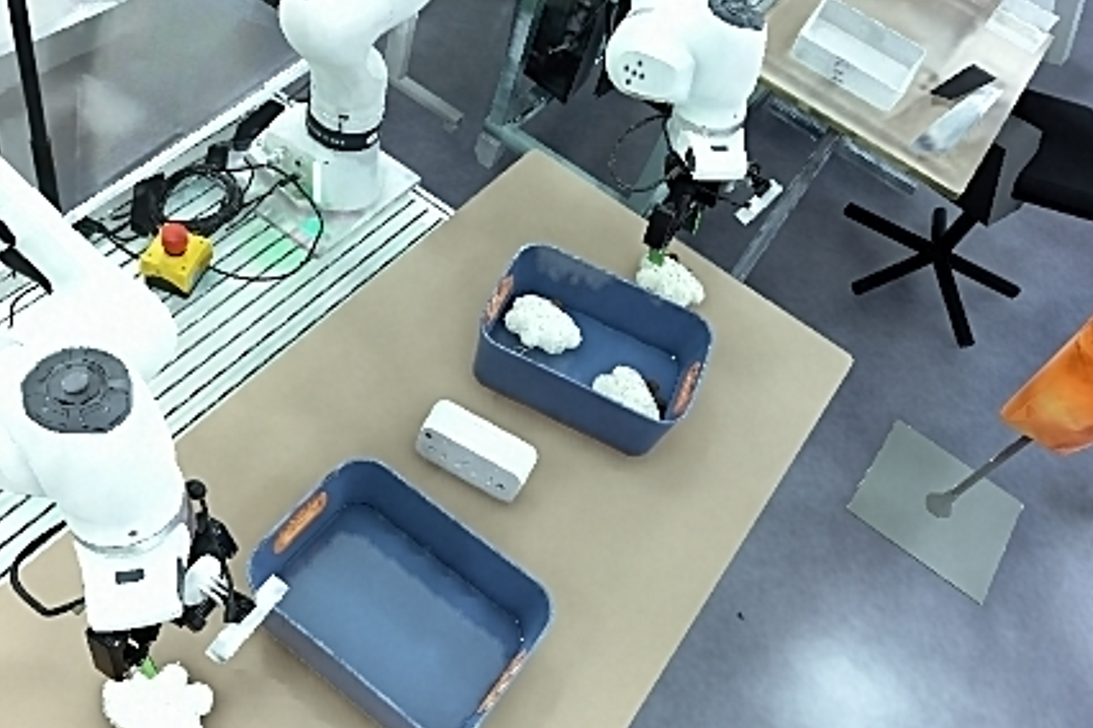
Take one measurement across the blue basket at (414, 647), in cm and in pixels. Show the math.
Actual span ≈ 28.6 cm
Opposite edges: (290, 512), (505, 691)
Apparent span = √((505 - 290)² + (691 - 512)²) = 280 px
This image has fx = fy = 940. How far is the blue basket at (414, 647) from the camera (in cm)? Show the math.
Depth = focal length · actual span / apparent span = 940 · 28.6 / 280 = 96.0 cm
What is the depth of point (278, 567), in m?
1.012
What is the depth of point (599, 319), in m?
1.313
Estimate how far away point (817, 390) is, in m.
1.344
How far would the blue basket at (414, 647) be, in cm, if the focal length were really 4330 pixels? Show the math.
Depth = focal length · actual span / apparent span = 4330 · 28.6 / 280 = 442.3 cm
